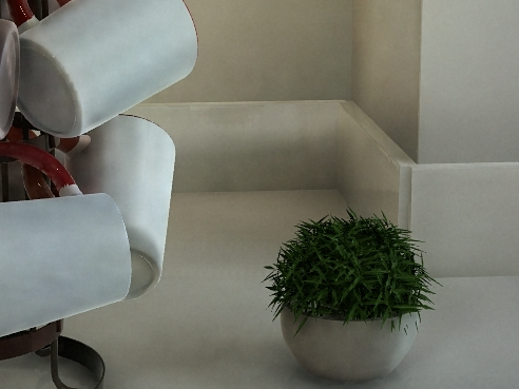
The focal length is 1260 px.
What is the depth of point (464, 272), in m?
1.164
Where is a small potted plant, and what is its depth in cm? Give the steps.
Location: (357, 273)
Opposite edges: (300, 366), (391, 224)
Size in pixels = sqrt((391 - 300)^2 + (366 - 224)^2) = 169 px
Actual size: about 12.5 cm
Depth = focal length * actual size / size in pixels = 1260 * 12.5 / 169 = 93.2 cm
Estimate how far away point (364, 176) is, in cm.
131.9
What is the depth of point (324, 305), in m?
0.912
